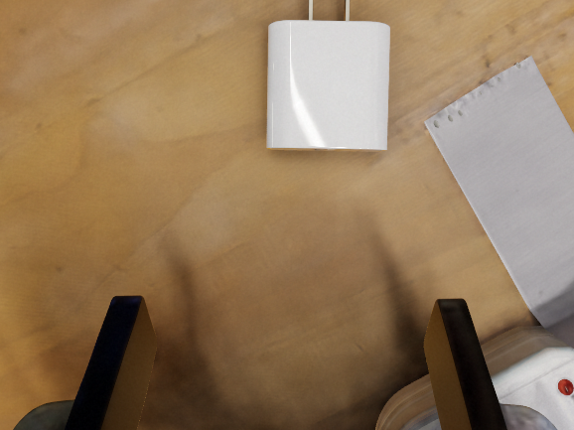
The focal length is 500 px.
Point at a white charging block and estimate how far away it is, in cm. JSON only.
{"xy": [341, 93], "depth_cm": 16.3}
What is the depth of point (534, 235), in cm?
19.1
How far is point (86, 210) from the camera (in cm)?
19.3
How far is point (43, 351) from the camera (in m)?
0.196
